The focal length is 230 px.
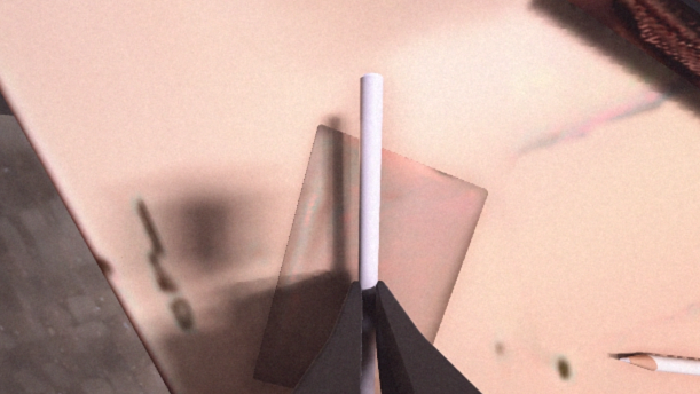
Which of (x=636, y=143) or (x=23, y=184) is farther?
(x=23, y=184)

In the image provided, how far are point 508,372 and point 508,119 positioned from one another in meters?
0.138

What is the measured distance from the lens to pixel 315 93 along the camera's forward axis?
100 millimetres

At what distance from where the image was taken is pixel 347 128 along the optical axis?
0.103 meters

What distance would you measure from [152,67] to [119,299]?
114 millimetres

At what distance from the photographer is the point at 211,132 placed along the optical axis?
0.103 meters

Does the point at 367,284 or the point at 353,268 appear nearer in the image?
the point at 367,284

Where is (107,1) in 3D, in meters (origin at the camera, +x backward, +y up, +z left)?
(-0.093, 0.076, 0.095)

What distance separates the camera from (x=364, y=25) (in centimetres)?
9.4

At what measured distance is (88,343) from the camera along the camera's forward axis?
46.90 inches

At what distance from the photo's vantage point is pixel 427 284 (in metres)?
0.116

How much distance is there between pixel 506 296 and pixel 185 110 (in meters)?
0.177

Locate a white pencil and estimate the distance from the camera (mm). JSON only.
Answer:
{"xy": [668, 363], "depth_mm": 121}

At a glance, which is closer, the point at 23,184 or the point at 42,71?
the point at 42,71

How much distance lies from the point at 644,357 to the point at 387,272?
0.485 ft

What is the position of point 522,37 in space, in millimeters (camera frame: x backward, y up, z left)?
(-95, 65, -71)

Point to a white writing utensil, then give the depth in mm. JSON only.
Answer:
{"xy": [372, 198], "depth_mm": 78}

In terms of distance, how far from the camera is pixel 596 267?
11.7cm

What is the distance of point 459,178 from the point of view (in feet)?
0.352
